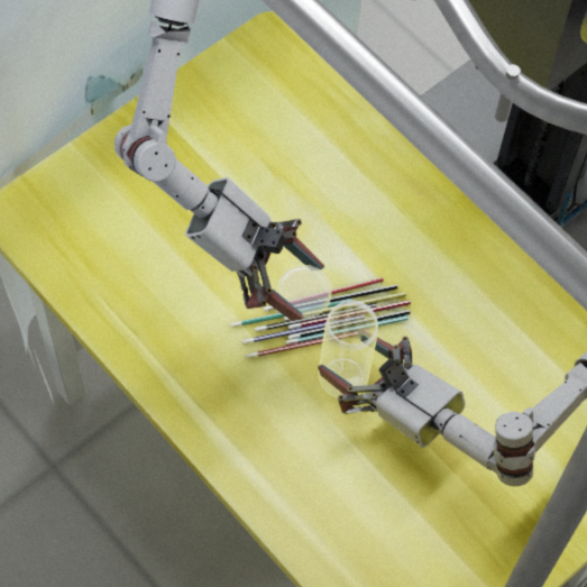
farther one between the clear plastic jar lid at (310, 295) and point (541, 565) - The clear plastic jar lid at (310, 295).
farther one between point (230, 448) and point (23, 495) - Point (23, 495).
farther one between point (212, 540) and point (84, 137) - Point (212, 540).
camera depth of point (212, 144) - 2.38 m.
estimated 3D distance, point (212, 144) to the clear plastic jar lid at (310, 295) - 0.46 m.
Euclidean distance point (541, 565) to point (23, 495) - 1.95 m.
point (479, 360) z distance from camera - 2.22 m.
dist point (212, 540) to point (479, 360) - 0.84 m.
